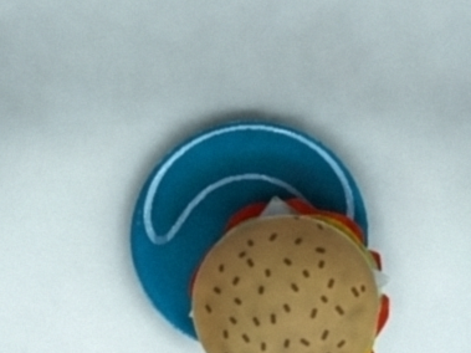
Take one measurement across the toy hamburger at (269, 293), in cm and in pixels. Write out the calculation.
Actual size ~ 6.7 cm
Edge pixels: (197, 268), (379, 333)
Apparent size = sqrt((379 - 197)**2 + (333 - 268)**2) = 193 px
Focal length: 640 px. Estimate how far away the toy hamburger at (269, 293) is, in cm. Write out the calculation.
Distance = focal length * actual size / apparent size = 640 * 6.7 / 193 = 22.2 cm
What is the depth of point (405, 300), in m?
0.287
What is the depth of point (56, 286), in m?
0.276
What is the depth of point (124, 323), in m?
0.282
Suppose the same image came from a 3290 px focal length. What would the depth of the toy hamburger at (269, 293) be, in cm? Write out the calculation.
Distance = focal length * actual size / apparent size = 3290 * 6.7 / 193 = 114.2 cm
